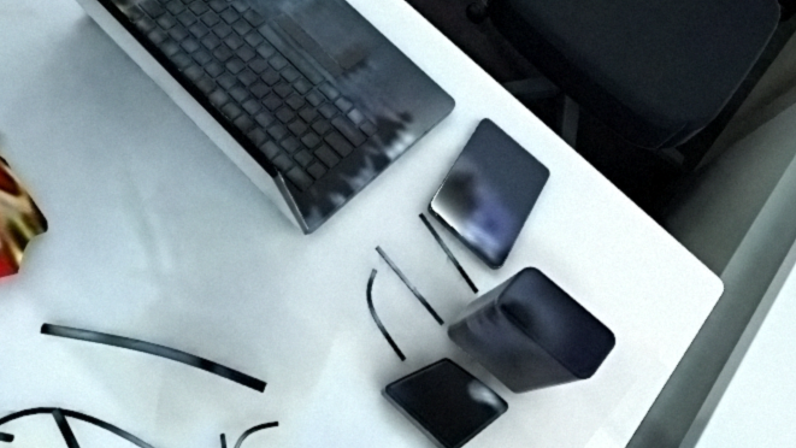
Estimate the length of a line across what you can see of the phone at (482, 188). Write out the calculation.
Physical size ≈ 9.6 cm
Opposite edges: (450, 168), (528, 217)
Apparent size = √((528 - 450)² + (217 - 168)²) = 92 px
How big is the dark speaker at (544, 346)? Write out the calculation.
Physical size ≈ 11.1 cm
Opposite edges: (482, 294), (583, 379)
Apparent size = √((583 - 482)² + (379 - 294)²) = 132 px
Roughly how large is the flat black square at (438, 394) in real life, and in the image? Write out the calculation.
Physical size ≈ 7.3 cm
Opposite edges: (414, 371), (479, 432)
Apparent size = √((479 - 414)² + (432 - 371)²) = 89 px
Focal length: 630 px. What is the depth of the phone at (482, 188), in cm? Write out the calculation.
Distance from the camera = focal length · physical size / apparent size = 630 · 9.6 / 92 = 65.7 cm
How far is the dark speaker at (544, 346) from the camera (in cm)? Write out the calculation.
Distance from the camera = focal length · physical size / apparent size = 630 · 11.1 / 132 = 53.0 cm
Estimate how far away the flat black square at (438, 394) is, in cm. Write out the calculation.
Distance from the camera = focal length · physical size / apparent size = 630 · 7.3 / 89 = 51.7 cm
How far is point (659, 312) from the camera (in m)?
0.657
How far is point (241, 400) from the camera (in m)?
0.536
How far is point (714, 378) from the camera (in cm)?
86.4
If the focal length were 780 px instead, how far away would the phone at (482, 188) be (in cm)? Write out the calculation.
Distance from the camera = focal length · physical size / apparent size = 780 · 9.6 / 92 = 81.4 cm
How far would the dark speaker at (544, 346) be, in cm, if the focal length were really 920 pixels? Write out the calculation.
Distance from the camera = focal length · physical size / apparent size = 920 · 11.1 / 132 = 77.4 cm
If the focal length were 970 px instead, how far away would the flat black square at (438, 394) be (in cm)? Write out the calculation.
Distance from the camera = focal length · physical size / apparent size = 970 · 7.3 / 89 = 79.6 cm
